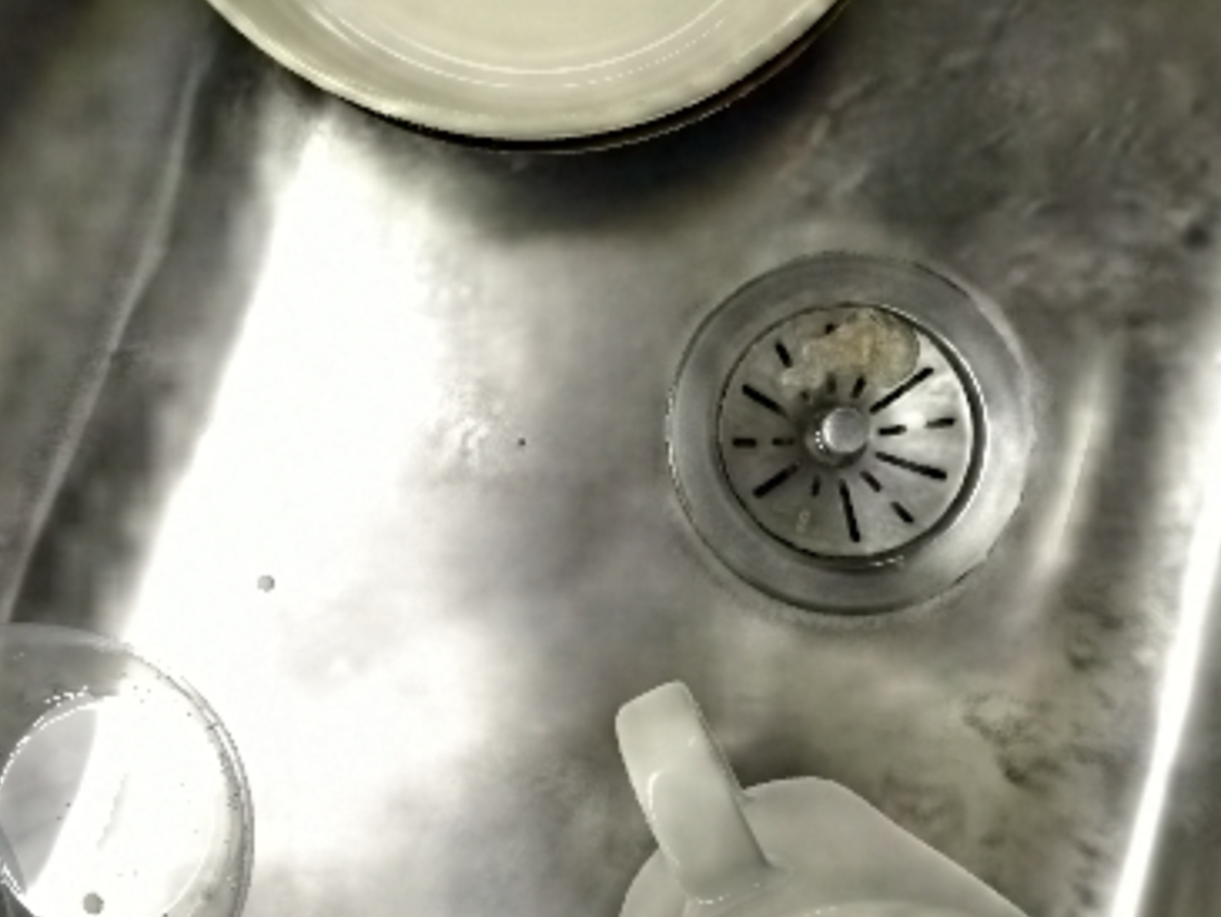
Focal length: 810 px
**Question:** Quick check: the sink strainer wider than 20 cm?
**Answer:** no

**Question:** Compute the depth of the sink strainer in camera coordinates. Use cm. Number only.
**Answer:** 27.8

